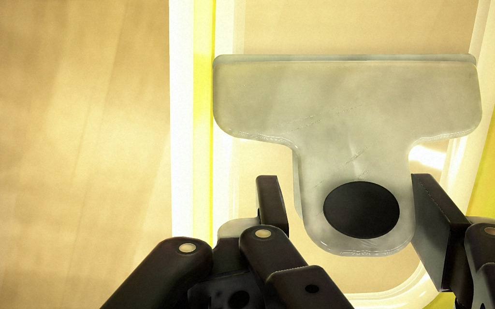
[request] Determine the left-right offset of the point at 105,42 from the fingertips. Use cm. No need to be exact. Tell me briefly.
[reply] My estimate is 8 cm to the left.
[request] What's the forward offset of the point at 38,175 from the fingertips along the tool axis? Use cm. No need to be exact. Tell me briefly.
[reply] About 3 cm.
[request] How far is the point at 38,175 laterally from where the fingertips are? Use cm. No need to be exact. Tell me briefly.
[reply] Around 11 cm to the left.
